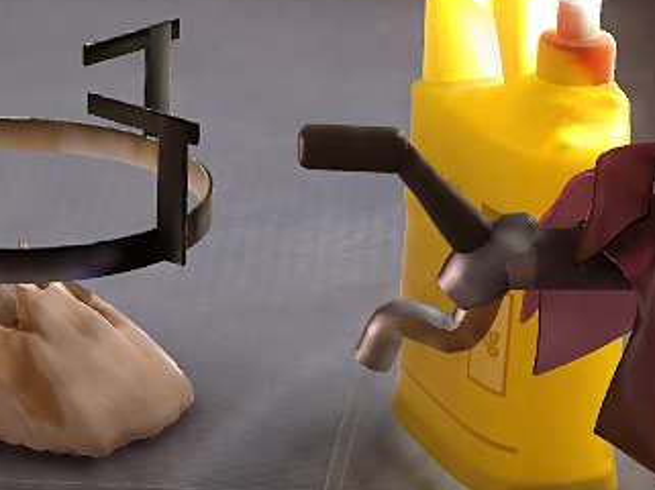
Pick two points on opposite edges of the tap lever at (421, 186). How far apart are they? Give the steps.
Actual size ≈ 7.6 cm
Edge pixels: (308, 124), (491, 225)
Apparent size = √((491 − 308)² + (225 − 124)²) = 209 px
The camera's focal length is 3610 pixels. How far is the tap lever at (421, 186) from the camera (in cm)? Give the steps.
Depth = focal length × actual size ÷ apparent size = 3610 × 7.6 ÷ 209 = 131.3 cm
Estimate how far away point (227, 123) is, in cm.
208.6
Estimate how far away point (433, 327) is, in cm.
132.8
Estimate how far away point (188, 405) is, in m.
1.678
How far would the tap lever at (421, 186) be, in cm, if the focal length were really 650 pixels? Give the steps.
Depth = focal length × actual size ÷ apparent size = 650 × 7.6 ÷ 209 = 23.6 cm
